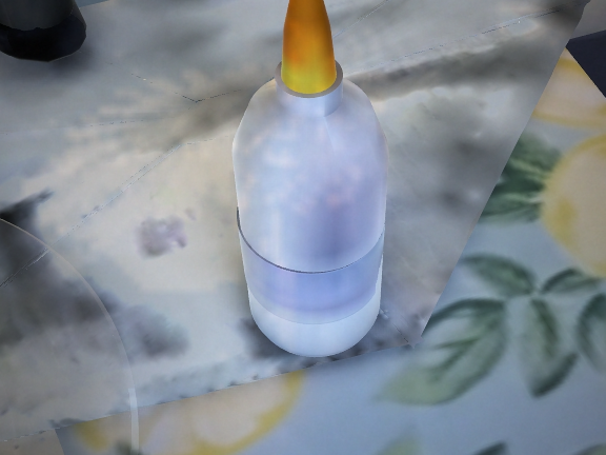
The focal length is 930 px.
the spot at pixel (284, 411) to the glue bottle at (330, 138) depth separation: 2.5 inches.
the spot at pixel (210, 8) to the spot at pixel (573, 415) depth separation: 5.7 inches.
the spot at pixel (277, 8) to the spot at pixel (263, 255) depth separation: 6.5 inches.
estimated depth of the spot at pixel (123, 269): 14.0 inches.
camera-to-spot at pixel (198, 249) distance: 14.1 inches.
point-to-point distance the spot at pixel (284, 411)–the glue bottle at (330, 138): 4.3 inches.
